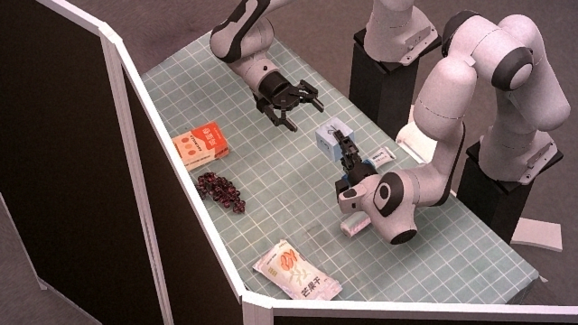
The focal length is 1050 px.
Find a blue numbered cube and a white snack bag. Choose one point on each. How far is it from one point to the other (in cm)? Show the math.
Blue numbered cube: pixel (331, 146), depth ≈ 263.2 cm
White snack bag: pixel (285, 259), depth ≈ 265.6 cm
Offset in the image plane ≈ 30.8 cm
Depth offset = 265.6 - 263.2 = 2.4 cm
Straight-line distance = √(offset in the image plane² + depth offset²) = √(30.8² + 2.4²) = 30.9 cm
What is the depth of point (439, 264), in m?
2.694
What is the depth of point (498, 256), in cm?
270.9
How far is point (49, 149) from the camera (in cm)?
241.6
